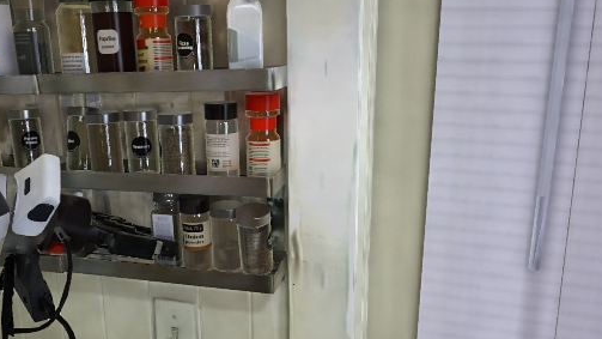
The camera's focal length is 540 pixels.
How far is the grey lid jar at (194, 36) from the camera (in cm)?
64.8
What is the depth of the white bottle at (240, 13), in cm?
63.3
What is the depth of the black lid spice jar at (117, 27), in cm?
65.9
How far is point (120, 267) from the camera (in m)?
0.746
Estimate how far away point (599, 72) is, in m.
0.669
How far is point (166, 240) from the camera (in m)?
0.714
